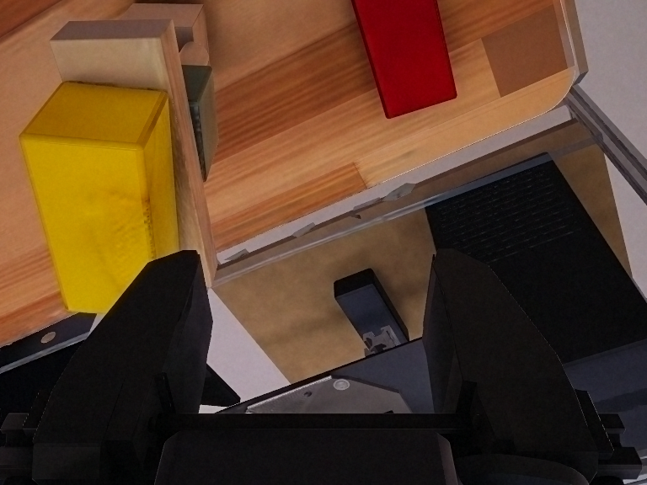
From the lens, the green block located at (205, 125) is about 19 centimeters away.
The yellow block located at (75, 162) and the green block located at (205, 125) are 6 centimeters apart.
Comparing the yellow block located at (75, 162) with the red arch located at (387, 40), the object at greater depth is the red arch.
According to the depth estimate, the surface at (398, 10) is 21 centimeters from the camera.
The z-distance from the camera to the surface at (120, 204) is 15 centimeters.
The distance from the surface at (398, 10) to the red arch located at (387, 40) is 1 centimeter.
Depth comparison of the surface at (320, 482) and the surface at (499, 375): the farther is the surface at (499, 375).
